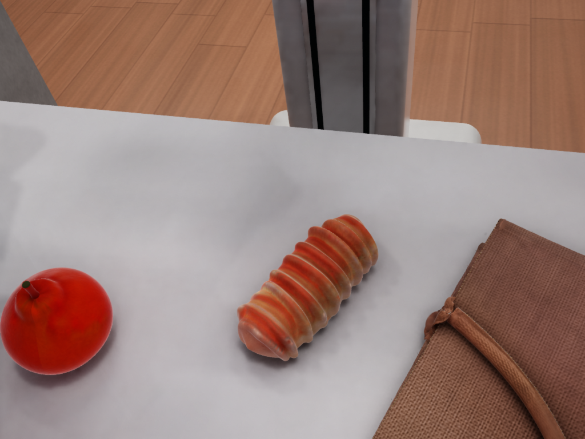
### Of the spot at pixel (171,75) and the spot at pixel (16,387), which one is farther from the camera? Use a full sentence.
When the spot at pixel (16,387) and the spot at pixel (171,75) are compared by camera distance, the farther is the spot at pixel (171,75).

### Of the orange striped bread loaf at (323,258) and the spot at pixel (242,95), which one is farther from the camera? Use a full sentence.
When the spot at pixel (242,95) and the orange striped bread loaf at (323,258) are compared by camera distance, the farther is the spot at pixel (242,95).

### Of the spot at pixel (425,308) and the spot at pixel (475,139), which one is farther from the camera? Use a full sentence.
When the spot at pixel (475,139) and the spot at pixel (425,308) are compared by camera distance, the farther is the spot at pixel (475,139).

